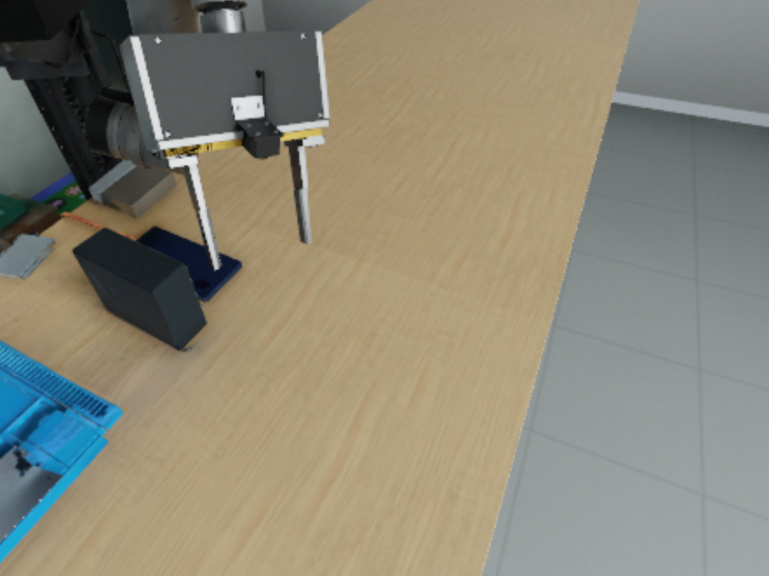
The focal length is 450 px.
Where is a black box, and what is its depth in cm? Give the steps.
Pixel: (171, 312)
Edge pixels: (75, 247), (206, 322)
Size in pixels = sqrt((206 - 75)^2 + (322 - 247)^2) = 151 px
Physical size ≈ 15.3 cm
Distance = focal length * physical size / size in pixels = 450 * 15.3 / 151 = 45.6 cm
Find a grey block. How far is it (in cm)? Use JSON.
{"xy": [143, 190], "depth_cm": 65.6}
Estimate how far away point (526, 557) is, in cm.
100.9
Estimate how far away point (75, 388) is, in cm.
46.2
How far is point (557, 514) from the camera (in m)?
1.065
